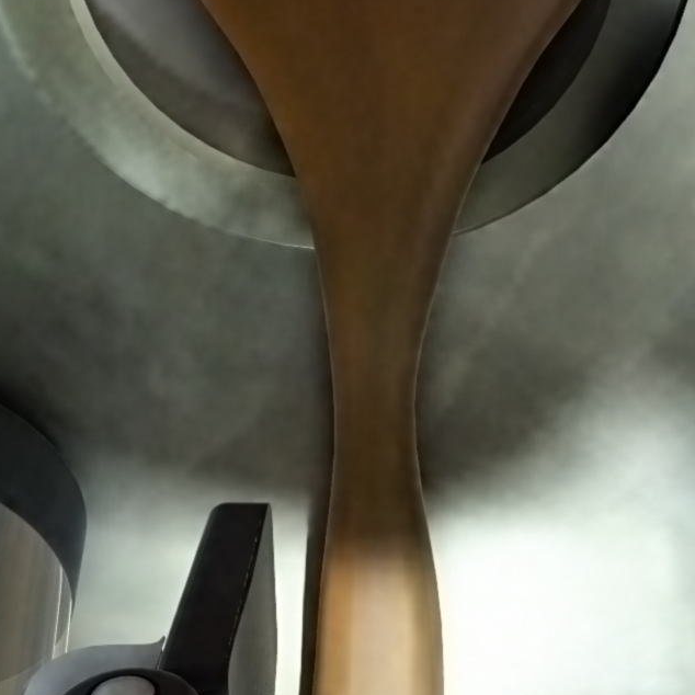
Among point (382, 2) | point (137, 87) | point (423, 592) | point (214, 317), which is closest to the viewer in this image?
point (382, 2)

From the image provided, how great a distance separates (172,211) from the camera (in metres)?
0.214

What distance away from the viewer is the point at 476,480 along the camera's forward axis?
0.256 metres

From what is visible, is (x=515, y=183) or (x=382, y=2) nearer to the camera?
(x=382, y=2)

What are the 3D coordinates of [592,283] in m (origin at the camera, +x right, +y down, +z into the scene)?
(0.045, -0.012, 0.223)

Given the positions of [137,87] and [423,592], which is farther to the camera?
[423,592]

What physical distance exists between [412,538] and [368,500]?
0.015 metres

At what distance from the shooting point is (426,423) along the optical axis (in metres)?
0.246

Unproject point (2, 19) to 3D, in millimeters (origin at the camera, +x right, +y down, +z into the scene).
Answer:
(-52, -49, 191)

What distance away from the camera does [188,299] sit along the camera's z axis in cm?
22.6

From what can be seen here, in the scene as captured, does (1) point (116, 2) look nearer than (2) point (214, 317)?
Yes

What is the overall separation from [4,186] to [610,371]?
0.116 metres

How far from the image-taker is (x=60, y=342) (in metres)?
0.232

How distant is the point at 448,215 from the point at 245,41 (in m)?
0.043

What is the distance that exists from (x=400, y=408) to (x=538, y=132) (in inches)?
2.30

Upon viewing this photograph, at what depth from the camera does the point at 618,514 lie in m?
0.263

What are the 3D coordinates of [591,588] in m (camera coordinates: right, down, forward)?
(0.057, 0.056, 0.279)

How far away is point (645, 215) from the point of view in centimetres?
21.3

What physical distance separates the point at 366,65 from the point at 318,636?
0.471ft

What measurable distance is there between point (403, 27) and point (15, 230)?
78 millimetres

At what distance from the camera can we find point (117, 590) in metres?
0.278

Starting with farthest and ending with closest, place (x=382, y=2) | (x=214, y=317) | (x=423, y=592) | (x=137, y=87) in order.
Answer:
(x=423, y=592) > (x=214, y=317) > (x=137, y=87) > (x=382, y=2)

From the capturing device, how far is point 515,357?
0.234 m
